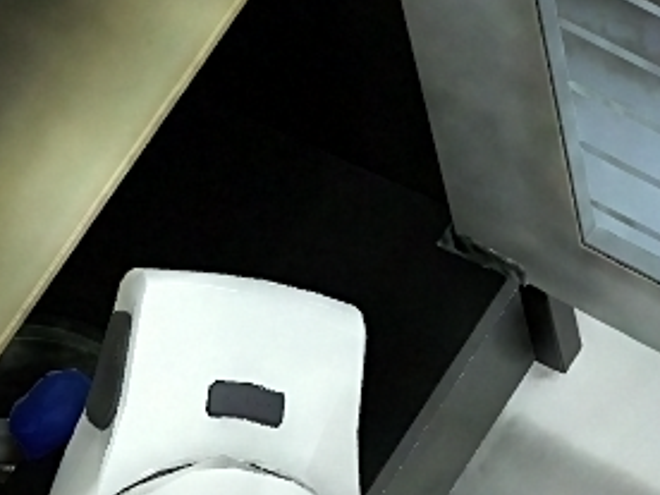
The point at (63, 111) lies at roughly 1.3 m from the camera.
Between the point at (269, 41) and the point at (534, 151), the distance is 0.1 m.
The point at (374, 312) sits 1.5 m from the camera.
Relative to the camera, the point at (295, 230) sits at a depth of 1.5 m.
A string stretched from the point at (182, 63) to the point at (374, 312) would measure 0.2 m.
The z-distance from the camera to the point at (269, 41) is 1.5 m.
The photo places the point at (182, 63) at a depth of 1.3 m.
